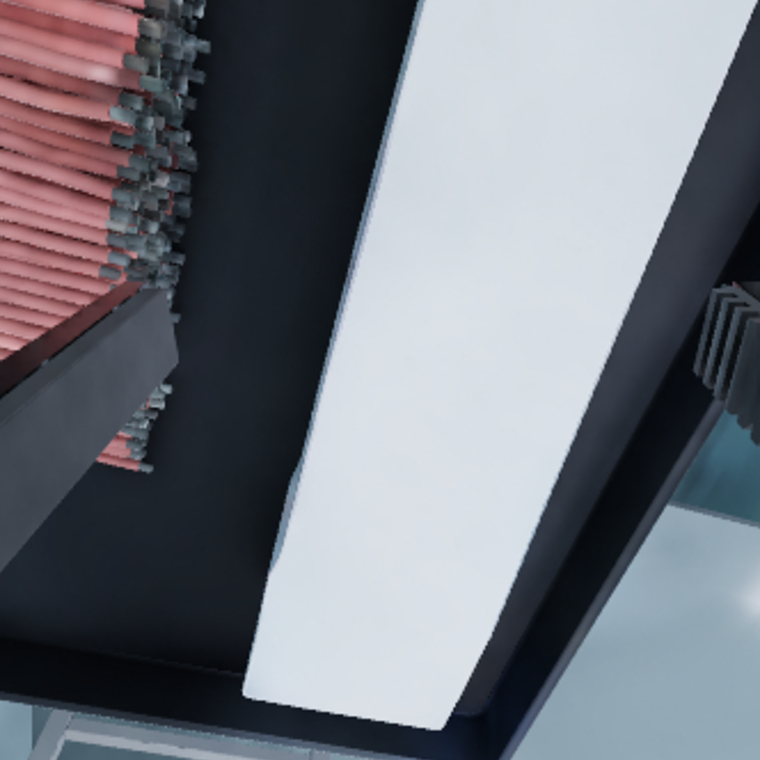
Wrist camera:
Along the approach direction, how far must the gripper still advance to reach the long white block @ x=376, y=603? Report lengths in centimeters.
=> roughly 6.2 centimeters
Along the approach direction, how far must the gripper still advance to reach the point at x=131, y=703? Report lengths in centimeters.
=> roughly 9.0 centimeters
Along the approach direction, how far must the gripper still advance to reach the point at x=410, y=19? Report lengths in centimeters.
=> roughly 11.7 centimeters
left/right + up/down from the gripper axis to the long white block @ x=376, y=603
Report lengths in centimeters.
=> 1.4 centimeters left; 11.1 centimeters down
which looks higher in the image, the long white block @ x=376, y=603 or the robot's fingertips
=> the robot's fingertips
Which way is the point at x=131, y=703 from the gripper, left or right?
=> left
